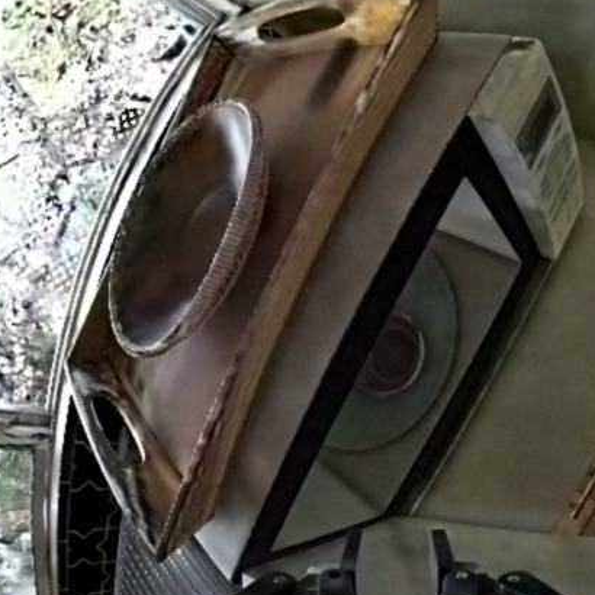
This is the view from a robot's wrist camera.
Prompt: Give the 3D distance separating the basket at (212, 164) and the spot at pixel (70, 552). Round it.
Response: Around 0.79 metres, point to point.

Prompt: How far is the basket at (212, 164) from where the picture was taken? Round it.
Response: Its depth is about 0.41 metres.

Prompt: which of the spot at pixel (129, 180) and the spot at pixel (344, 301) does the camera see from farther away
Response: The farther one is the spot at pixel (129, 180).

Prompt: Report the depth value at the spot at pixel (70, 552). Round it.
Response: 0.64 metres from the camera.

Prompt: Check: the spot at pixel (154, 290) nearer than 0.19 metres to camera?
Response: no

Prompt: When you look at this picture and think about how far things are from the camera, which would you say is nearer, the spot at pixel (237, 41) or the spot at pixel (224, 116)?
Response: The spot at pixel (224, 116).

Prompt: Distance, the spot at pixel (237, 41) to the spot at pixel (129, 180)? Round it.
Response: The distance is about 0.28 metres.

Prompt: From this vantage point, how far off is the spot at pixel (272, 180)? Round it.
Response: Estimated at 0.36 metres.

